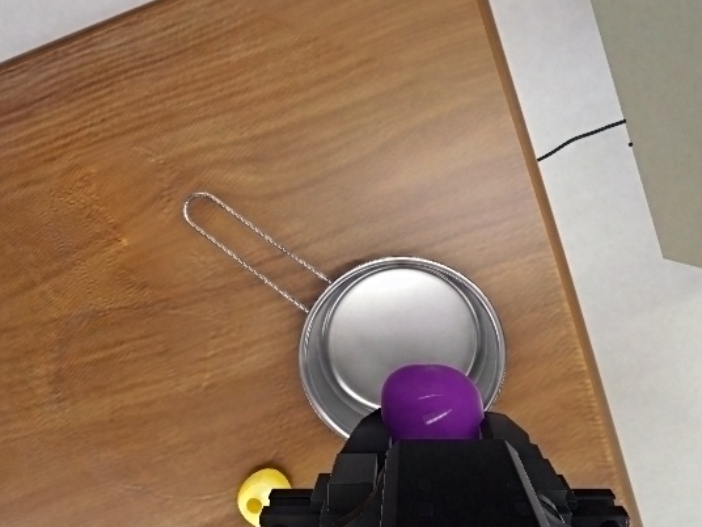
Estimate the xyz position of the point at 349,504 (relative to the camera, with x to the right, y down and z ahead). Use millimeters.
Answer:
(0, 62, 103)

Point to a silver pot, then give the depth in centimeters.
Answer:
(388, 298), 20.8 centimeters

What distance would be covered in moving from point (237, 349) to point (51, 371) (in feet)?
0.333

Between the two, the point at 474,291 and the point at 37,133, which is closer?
the point at 474,291

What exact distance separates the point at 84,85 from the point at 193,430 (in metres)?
0.184

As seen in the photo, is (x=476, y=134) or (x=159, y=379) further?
(x=159, y=379)

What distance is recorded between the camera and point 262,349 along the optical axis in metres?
0.222

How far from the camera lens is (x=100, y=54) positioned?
212 mm

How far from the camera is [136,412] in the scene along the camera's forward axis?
0.237 meters

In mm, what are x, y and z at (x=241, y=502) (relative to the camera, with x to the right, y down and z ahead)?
(-54, 124, 216)

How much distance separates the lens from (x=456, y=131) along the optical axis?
0.632 ft

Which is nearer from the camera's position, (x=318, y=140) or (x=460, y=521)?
(x=460, y=521)

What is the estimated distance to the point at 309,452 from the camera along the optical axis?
22.8 cm

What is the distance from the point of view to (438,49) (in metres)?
0.188

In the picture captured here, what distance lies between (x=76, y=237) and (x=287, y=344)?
0.120 metres

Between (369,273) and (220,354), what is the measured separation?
9.2cm

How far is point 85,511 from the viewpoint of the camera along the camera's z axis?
0.251 m

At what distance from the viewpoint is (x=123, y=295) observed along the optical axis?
0.228m
